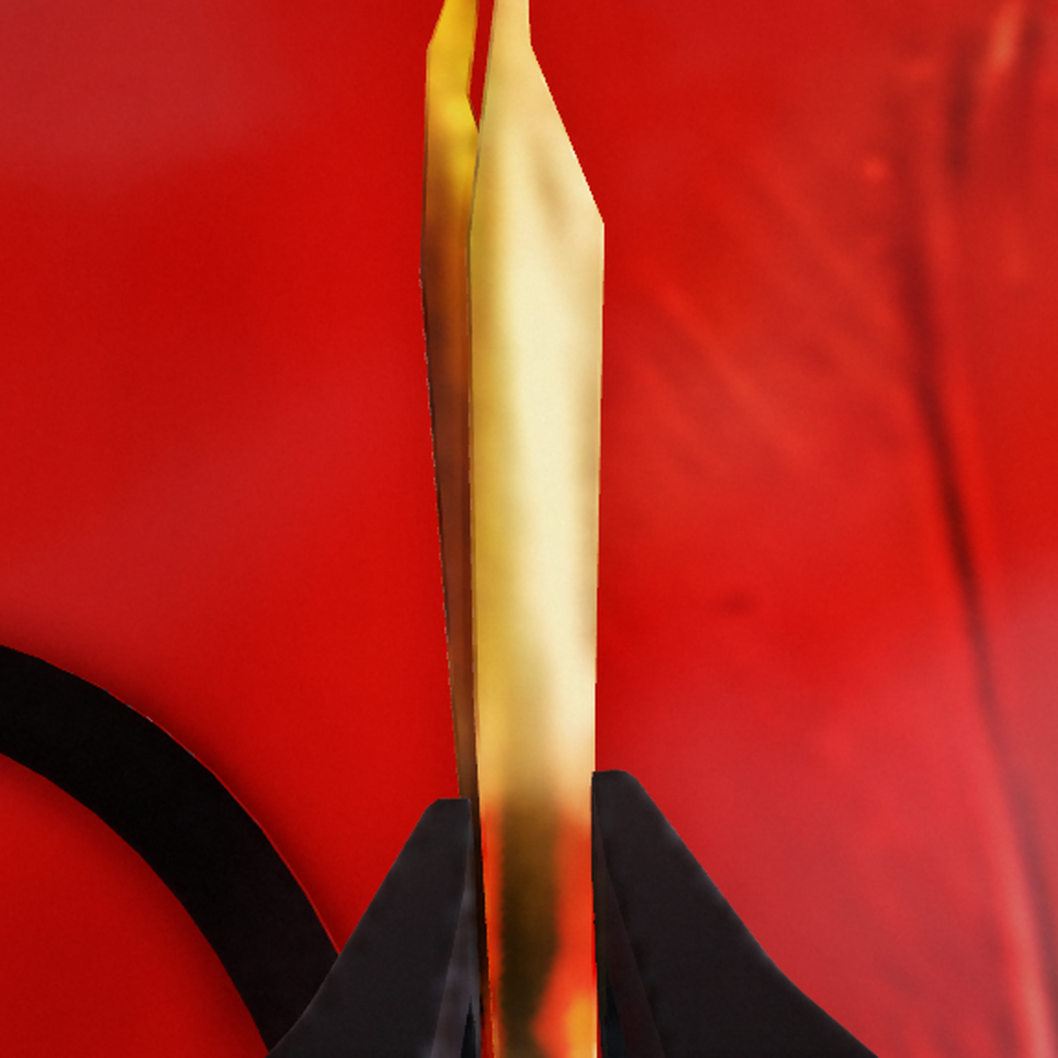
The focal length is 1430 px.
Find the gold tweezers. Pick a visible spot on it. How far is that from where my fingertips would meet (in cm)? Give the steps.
Where the fingertips would meet: at (533, 846), depth ≈ 11.4 cm
Gold tweezers: at (495, 384), depth ≈ 12.4 cm
Forward = object depth - fingertip depth = 12.4 - 11.4 = 1.0 cm
Right of the fingertips ≈ -0.3 cm
Down from the fingertips ≈ -3.8 cm
Straight-line distance = √(forward² + right² + down²) = √(1.0² + (-0.3)² + (-3.8)²) = 3.9 cm
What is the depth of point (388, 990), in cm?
8.1
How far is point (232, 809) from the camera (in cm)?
14.9
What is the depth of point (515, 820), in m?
0.115
